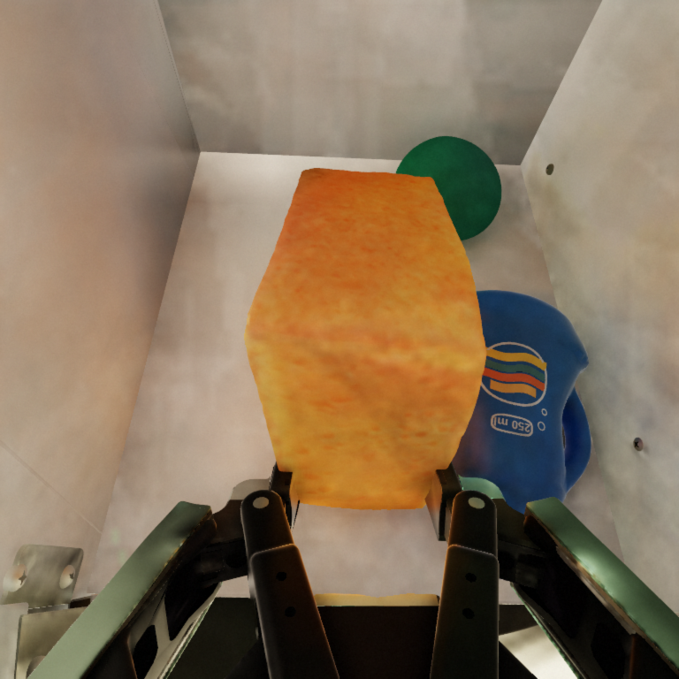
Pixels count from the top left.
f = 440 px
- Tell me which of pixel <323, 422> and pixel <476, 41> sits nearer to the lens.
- Pixel <323, 422>
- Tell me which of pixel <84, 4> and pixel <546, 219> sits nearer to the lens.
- Pixel <84, 4>
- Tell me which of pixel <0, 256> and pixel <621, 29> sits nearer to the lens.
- Pixel <0, 256>
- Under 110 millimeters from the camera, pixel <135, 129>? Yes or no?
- No
